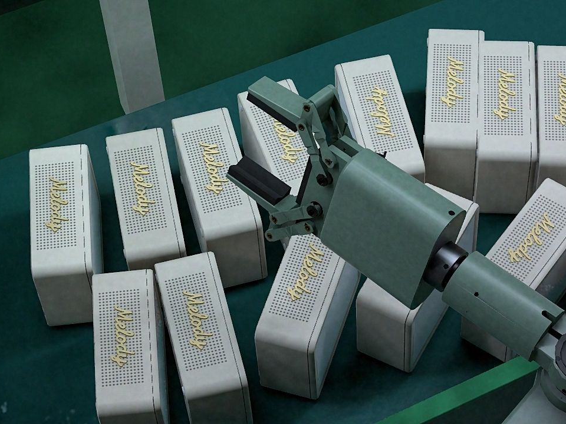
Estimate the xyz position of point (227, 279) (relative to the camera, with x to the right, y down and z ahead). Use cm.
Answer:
(-5.1, 6.2, 157.4)

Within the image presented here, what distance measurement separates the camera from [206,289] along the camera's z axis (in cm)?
147.6

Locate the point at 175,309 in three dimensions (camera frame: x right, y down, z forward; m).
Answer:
(-0.092, 0.084, 1.466)

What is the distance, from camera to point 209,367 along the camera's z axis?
4.700 feet

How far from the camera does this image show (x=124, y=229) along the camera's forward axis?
1515 mm

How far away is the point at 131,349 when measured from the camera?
56.93 inches

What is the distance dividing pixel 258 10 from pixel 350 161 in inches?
22.09

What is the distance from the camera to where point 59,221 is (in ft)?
4.993

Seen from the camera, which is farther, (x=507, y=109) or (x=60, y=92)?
(x=60, y=92)

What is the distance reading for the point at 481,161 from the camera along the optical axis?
1549 millimetres

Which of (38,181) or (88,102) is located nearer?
(38,181)

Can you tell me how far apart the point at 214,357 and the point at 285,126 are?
0.816 feet

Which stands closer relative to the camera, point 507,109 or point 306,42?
point 507,109

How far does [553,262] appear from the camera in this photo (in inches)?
58.09

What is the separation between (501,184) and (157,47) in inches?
16.93

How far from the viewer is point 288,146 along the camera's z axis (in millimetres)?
1557

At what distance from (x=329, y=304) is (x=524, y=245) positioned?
179 millimetres
